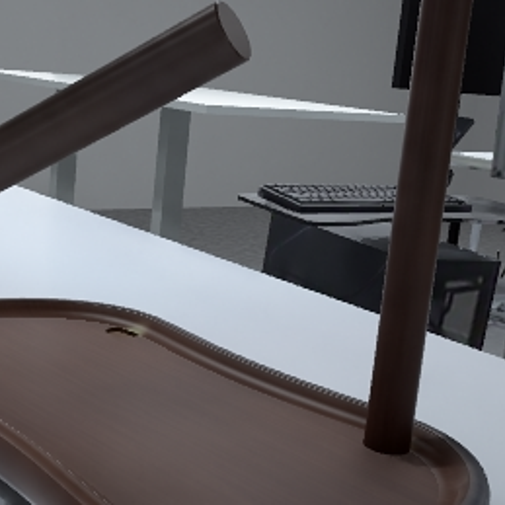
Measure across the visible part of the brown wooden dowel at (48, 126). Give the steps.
Physical size ~ 1.5 cm
Endpoints: (35, 103), (65, 157)
Size in the image = sqrt((65 - 35)**2 + (157 - 103)**2) = 62 px
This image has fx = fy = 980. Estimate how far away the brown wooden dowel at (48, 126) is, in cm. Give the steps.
Depth = focal length * physical size / size in the image = 980 * 1.5 / 62 = 23.7 cm
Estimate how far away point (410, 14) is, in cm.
195.1
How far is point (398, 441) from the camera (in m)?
0.31
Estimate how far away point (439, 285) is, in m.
1.90
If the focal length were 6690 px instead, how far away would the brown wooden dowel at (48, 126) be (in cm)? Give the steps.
Depth = focal length * physical size / size in the image = 6690 * 1.5 / 62 = 161.9 cm
